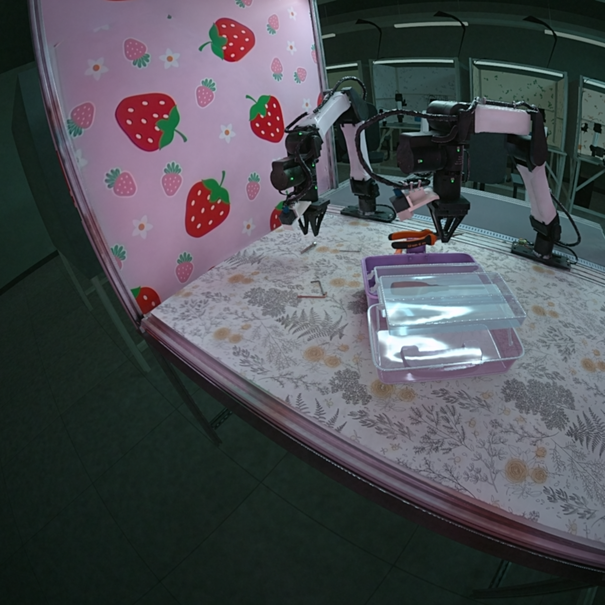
Estimate the camera's range to the orange pliers near 427,236. A rough figure will do. Tell me briefly. -> Estimated at 23 in.
What depth does the camera see the purple clear tool box near 467,324 at? A rough figure will do. Tell me briefly. -> Roughly 16 in.
What depth would a depth sensor at the camera report for pixel 423,260? A rough figure will do. Tell me briefly. -> I'd estimate 27 in.
Taking depth into account, what's the distance between pixel 592,414 and the orange pliers near 427,236? A rough figure will do. Tell me briefly. -> Roughly 19 in.
